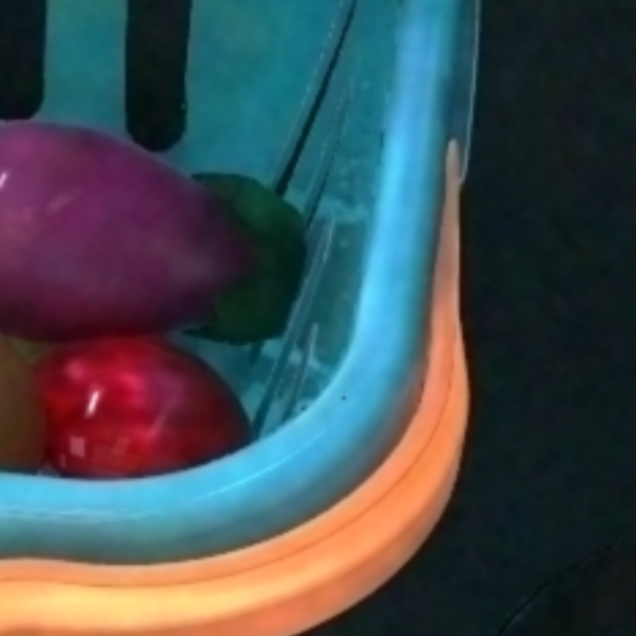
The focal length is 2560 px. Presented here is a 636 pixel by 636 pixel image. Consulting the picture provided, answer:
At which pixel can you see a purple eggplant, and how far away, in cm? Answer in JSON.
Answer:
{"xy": [167, 248], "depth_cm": 45.9}

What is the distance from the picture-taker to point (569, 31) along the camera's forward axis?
620 millimetres

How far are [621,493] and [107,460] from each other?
119 mm

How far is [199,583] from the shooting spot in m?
0.327

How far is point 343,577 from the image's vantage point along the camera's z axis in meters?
0.333

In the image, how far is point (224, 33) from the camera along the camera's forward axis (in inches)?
21.26

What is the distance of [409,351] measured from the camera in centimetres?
35.3

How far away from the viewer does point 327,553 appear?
333 mm

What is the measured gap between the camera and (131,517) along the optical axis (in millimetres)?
328

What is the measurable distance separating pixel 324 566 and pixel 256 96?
0.223 meters

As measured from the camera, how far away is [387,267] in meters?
0.361

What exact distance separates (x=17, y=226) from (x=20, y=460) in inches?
1.67

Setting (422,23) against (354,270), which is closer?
(354,270)

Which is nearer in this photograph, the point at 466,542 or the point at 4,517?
the point at 4,517

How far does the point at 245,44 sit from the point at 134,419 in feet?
0.388

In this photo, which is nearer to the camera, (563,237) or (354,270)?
(354,270)

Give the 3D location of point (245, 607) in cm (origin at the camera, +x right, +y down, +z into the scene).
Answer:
(-0.9, 3.7, 32.6)

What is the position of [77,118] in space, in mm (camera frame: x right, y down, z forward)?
(-52, -43, 559)
